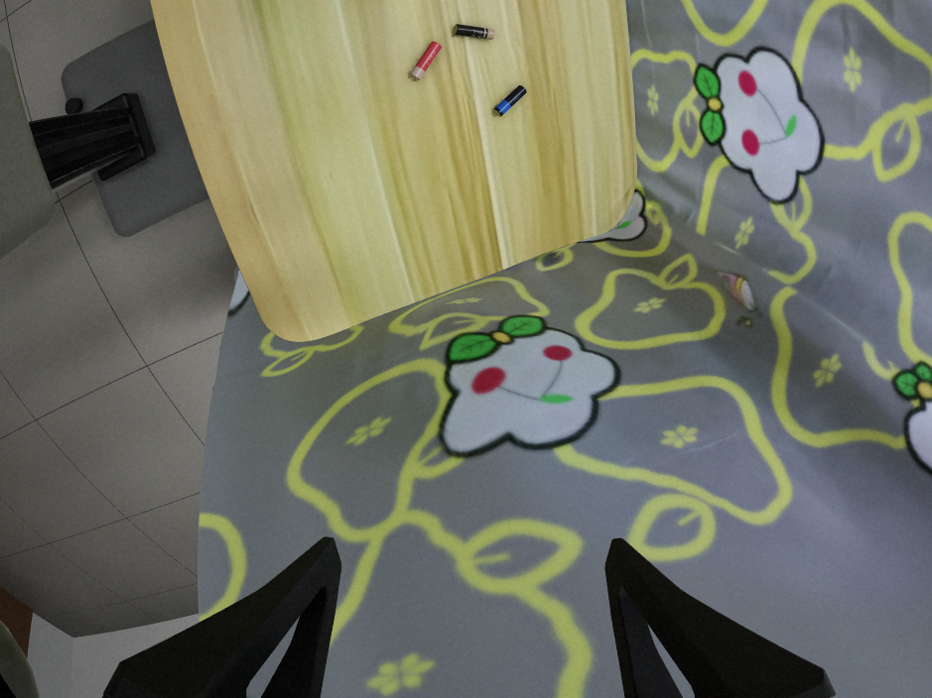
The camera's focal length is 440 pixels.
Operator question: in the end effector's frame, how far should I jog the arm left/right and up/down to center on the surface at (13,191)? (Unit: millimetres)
The gripper should go 316 millimetres left and 129 millimetres up.
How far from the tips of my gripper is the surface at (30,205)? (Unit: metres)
Something like 0.361 metres.
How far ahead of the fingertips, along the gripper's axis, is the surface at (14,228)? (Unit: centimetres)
About 9.6 centimetres.
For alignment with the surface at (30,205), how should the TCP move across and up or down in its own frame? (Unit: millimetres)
Aligning the claw with the surface at (30,205) in the gripper frame takes 319 millimetres left and 116 millimetres up.
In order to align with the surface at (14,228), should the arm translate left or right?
Left!
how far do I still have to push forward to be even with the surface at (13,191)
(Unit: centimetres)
10.4 centimetres from the fingertips.
